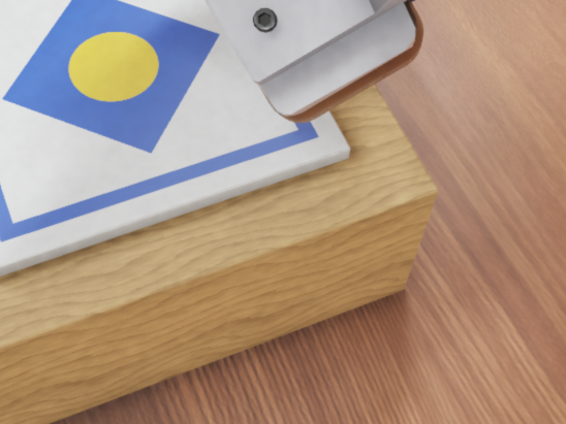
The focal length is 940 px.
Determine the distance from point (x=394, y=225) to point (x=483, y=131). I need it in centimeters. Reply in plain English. Measured in 3D, the distance from point (x=394, y=225) to point (x=483, y=131) is 11.5cm.
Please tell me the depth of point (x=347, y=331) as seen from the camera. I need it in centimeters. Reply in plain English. Point (x=347, y=331) lies at roughly 35.4cm from the camera.
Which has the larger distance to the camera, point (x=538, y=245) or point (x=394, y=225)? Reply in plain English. Of point (x=538, y=245) and point (x=394, y=225), the more remote from the camera is point (x=538, y=245).
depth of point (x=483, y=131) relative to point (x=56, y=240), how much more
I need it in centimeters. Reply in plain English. Taking point (x=56, y=240) as the reference, point (x=483, y=131) is farther away by 12.5cm.
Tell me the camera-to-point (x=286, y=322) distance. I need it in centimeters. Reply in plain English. From the viewpoint of this photo, point (x=286, y=322) is 34.0cm away.
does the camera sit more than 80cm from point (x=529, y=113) No
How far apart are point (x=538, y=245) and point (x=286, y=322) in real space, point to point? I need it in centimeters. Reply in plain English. Taking depth into account, point (x=538, y=245) and point (x=286, y=322) are 11.0cm apart.
